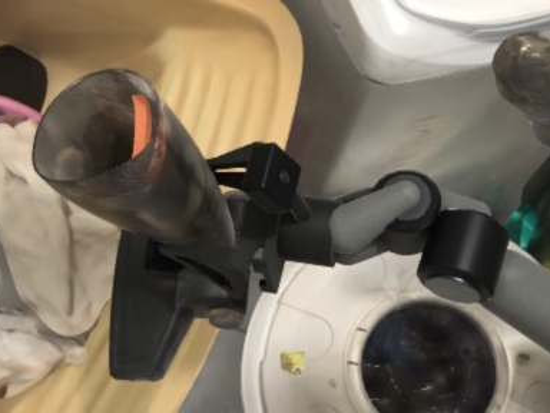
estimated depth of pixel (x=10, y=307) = 42.2 inches
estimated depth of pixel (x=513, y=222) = 68.8 inches
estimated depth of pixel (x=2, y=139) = 43.1 inches
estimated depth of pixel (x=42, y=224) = 41.9 inches
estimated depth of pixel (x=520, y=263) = 35.5 inches
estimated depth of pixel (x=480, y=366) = 59.7 inches
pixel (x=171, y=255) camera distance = 36.9 inches
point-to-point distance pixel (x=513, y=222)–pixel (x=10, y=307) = 36.6 inches
